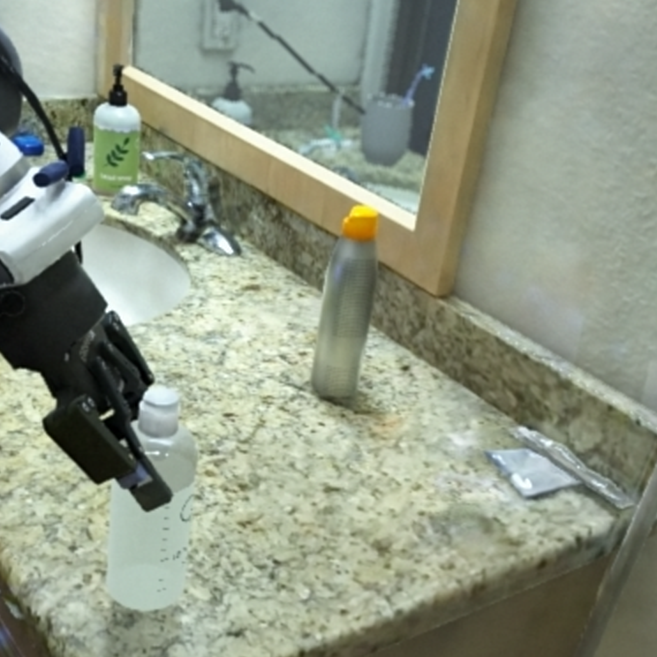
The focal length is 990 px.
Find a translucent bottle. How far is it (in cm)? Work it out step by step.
Position in the image: (156, 546)
Edges: (109, 512), (190, 520)
Span in the image = sqrt((190 - 109)^2 + (520 - 512)^2) = 81 px
Real span ≈ 5.5 cm
Distance = focal length * real span / span in the image = 990 * 5.5 / 81 = 67.2 cm
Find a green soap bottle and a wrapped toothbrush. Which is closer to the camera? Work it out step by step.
Green soap bottle: pixel (124, 168), depth ≈ 145.7 cm
Wrapped toothbrush: pixel (558, 449), depth ≈ 97.2 cm
Depths: 97.2 < 145.7
Answer: wrapped toothbrush
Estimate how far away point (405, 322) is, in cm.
114.5
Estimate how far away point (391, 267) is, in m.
1.143
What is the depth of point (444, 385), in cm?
108.7
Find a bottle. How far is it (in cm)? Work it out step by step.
Position in the image: (345, 345)
Edges: (332, 395), (358, 240)
Span in the image = sqrt((358 - 332)^2 + (395 - 240)^2) = 157 px
Real span ≈ 16.5 cm
Distance = focal length * real span / span in the image = 990 * 16.5 / 157 = 104.0 cm
